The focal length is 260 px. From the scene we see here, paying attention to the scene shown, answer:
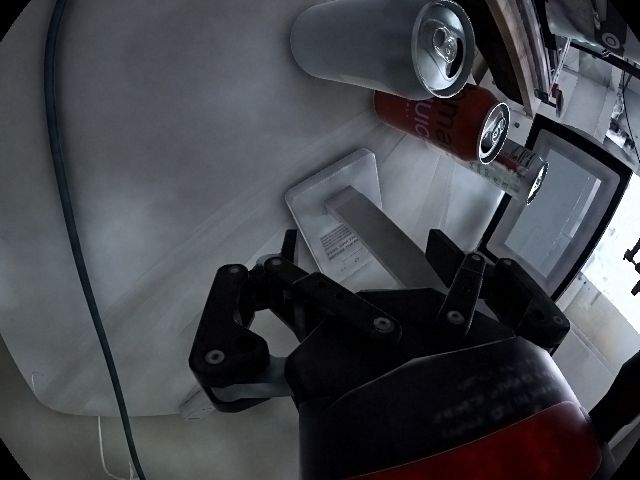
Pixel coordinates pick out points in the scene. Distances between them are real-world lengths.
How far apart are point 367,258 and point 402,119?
0.211 m

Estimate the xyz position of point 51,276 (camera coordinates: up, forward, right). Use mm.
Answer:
(-34, 148, -253)

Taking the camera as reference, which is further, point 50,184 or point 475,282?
point 50,184

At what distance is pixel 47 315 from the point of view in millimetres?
158

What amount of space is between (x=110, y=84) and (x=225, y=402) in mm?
197

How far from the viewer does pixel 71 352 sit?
196 millimetres

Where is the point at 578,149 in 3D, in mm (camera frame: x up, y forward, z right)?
(208, 356, 595)

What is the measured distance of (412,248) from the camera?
0.209 m

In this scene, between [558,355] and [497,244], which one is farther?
[558,355]

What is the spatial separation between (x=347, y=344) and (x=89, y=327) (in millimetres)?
305

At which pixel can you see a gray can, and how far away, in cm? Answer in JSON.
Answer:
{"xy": [414, 61], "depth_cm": 8.9}

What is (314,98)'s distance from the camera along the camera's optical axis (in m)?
0.202

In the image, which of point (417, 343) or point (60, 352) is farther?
point (60, 352)

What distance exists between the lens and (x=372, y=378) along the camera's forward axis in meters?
0.062

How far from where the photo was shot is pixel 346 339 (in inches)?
3.00

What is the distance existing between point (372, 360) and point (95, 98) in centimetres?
21.7

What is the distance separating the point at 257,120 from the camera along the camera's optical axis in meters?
0.190

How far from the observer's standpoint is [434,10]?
77 mm
